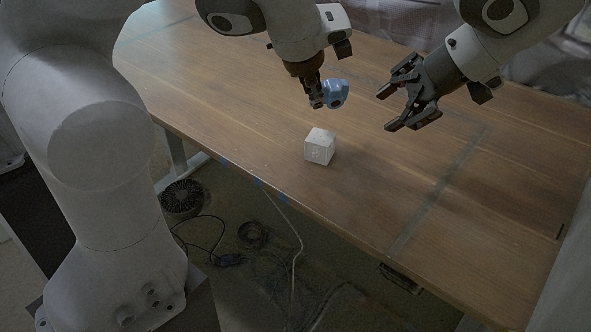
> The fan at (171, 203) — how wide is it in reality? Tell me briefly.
About 0.21 meters.
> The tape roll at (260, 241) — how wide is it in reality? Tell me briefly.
About 0.12 meters.
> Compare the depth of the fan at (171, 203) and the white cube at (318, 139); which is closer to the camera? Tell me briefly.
The white cube is nearer.
